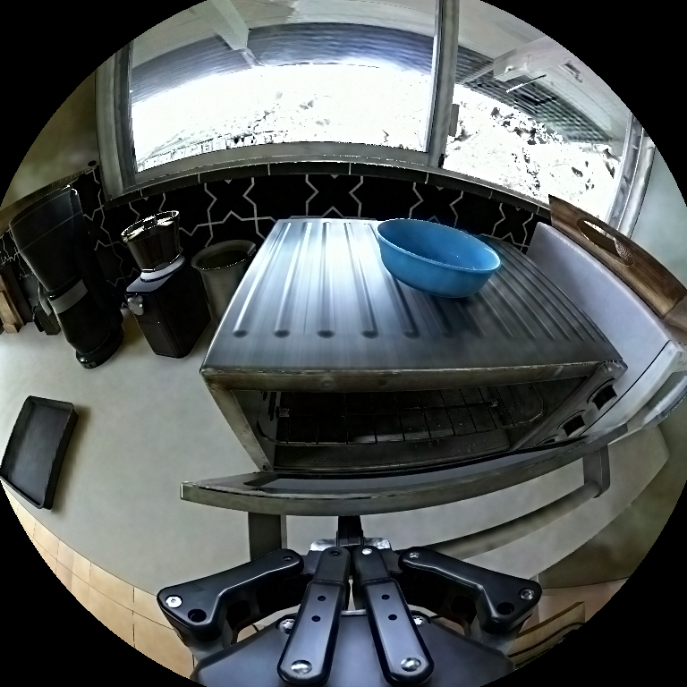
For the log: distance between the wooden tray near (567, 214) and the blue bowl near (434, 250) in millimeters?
Roughly 375 millimetres.
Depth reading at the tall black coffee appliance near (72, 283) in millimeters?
Roughly 312 millimetres.
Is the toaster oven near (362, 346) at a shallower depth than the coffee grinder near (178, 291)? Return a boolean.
True
